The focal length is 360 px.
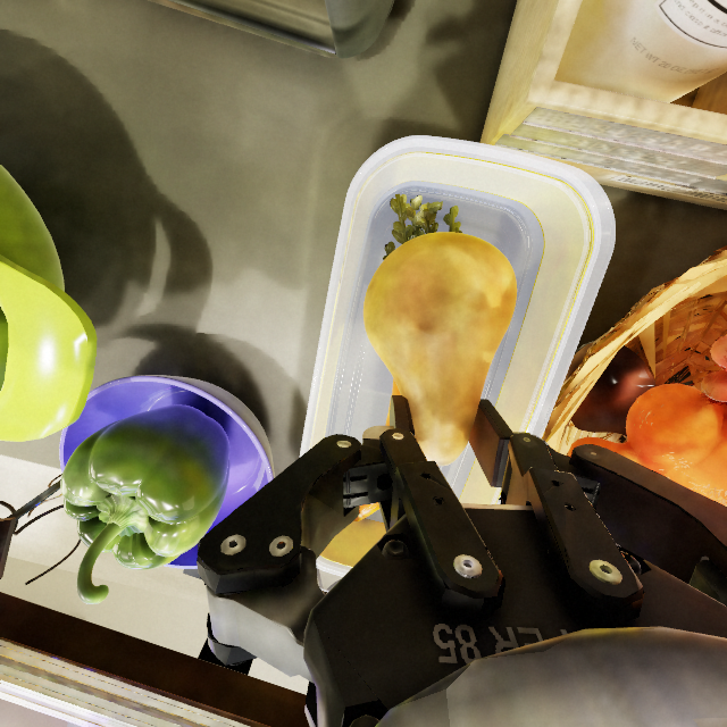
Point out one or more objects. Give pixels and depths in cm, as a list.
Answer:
- green bell pepper (126,468): 17.5 cm
- orange carrot (397,203): 18.3 cm
- brown pear-shaped vegetable (440,356): 14.4 cm

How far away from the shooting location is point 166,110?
0.211 m

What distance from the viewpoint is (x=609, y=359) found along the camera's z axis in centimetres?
17.1

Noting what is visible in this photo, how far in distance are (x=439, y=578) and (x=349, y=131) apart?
22.2 cm

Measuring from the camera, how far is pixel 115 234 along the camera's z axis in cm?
23.4

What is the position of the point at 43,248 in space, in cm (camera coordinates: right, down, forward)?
(-16.8, -6.1, 19.1)

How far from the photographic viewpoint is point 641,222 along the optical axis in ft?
0.682

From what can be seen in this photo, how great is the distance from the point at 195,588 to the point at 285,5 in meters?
1.819

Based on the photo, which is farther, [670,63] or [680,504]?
[670,63]

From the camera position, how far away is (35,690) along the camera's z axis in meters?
0.302

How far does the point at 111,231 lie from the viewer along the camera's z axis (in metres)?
0.234

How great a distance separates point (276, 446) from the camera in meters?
0.270

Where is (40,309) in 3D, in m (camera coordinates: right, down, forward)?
(-0.141, -0.024, 0.159)

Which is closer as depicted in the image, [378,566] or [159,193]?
[378,566]

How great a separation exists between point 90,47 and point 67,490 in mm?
241

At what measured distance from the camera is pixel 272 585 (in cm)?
7.4

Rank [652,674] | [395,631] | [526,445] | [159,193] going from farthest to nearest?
[159,193]
[526,445]
[395,631]
[652,674]
